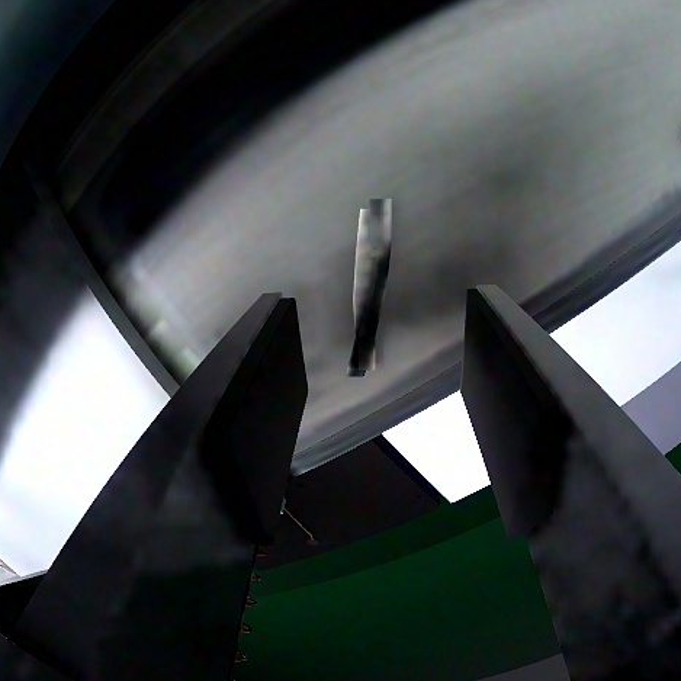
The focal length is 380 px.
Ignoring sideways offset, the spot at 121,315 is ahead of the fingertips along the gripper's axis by 1.1 centimetres.
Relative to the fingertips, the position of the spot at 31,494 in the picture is lower.
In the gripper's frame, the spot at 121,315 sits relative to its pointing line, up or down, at 0.3 centimetres up.
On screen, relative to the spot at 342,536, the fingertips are higher.
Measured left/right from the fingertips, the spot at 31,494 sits 18.0 centimetres to the left.
